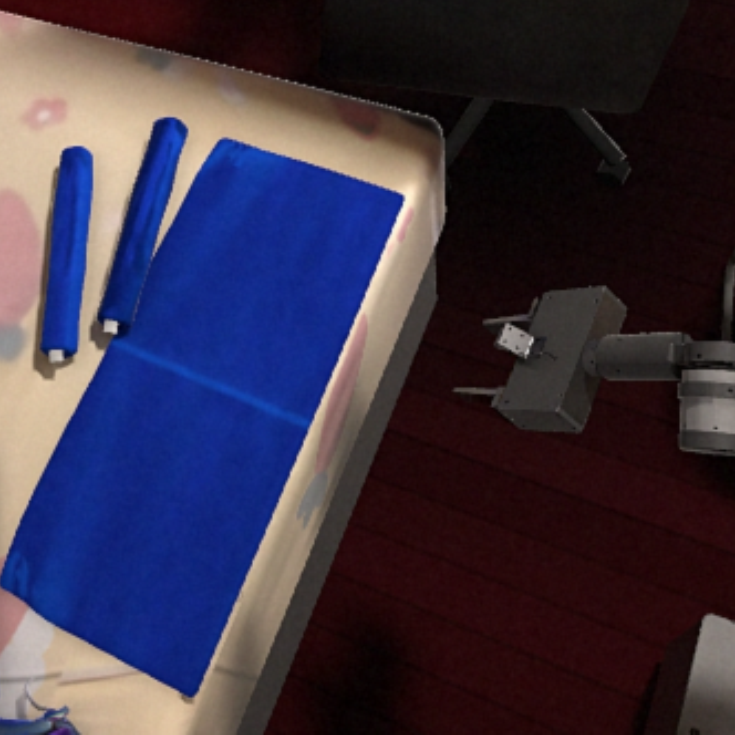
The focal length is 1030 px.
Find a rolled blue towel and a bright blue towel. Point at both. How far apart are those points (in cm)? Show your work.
Rolled blue towel: pixel (147, 218), depth ≈ 140.6 cm
Bright blue towel: pixel (273, 262), depth ≈ 137.9 cm
Difference in the image plane ≈ 18.2 cm
Depth difference = 140.6 - 137.9 = 2.7 cm
Total distance = sqrt(difference in the image plane^2 + depth difference^2) = sqrt(18.2^2 + 2.7^2) = 18.4 cm
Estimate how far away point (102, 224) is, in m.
1.466
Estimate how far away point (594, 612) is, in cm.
162.5
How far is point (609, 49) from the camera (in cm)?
134.0
